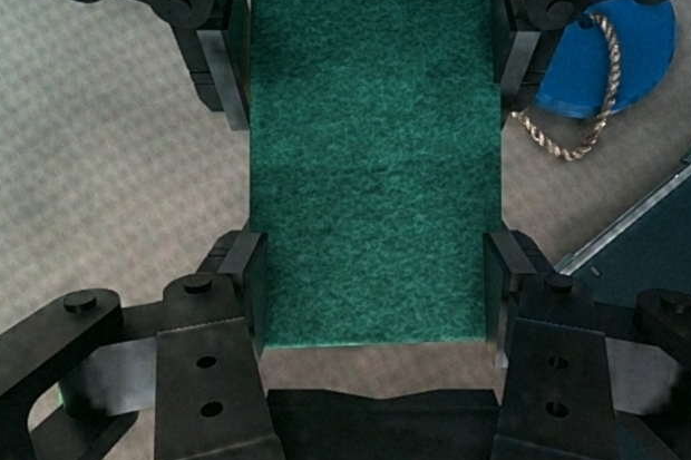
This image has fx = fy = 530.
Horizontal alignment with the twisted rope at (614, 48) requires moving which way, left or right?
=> right
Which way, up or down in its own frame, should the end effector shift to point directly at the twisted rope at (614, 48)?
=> up
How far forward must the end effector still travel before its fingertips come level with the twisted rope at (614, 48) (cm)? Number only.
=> 17.7
